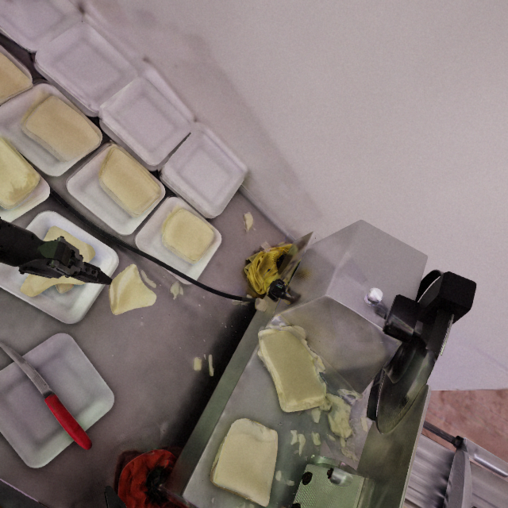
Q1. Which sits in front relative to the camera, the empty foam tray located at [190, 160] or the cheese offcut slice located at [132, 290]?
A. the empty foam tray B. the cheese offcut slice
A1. B.

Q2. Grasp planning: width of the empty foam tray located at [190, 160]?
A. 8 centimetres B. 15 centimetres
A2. B.

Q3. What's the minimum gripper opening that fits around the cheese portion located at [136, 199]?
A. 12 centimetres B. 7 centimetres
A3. A.

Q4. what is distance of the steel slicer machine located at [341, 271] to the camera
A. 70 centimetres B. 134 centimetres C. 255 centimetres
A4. A.

